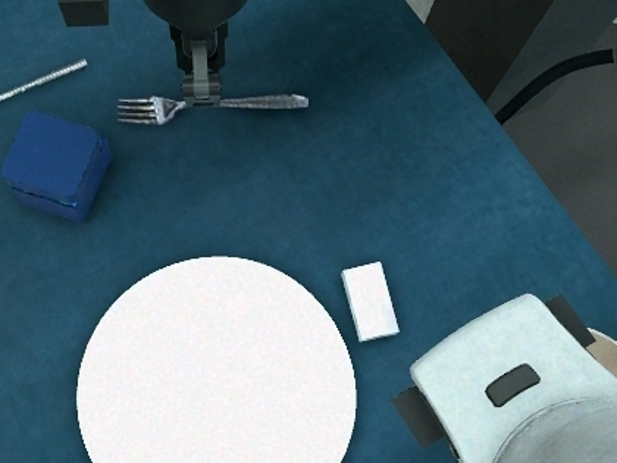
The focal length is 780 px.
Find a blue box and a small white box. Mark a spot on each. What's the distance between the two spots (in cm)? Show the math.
Blue box: at (62, 163), depth ≈ 60.1 cm
Small white box: at (356, 280), depth ≈ 61.7 cm
Offset in the image plane ≈ 24.7 cm
Depth offset = 61.7 - 60.1 = 1.6 cm
Distance = √(offset in the image plane² + depth offset²) = √(24.7² + 1.6²) = 24.8 cm
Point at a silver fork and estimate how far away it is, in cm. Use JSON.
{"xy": [268, 100], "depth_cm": 67.0}
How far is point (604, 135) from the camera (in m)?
1.29
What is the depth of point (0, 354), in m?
0.61
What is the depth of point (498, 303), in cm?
62.3
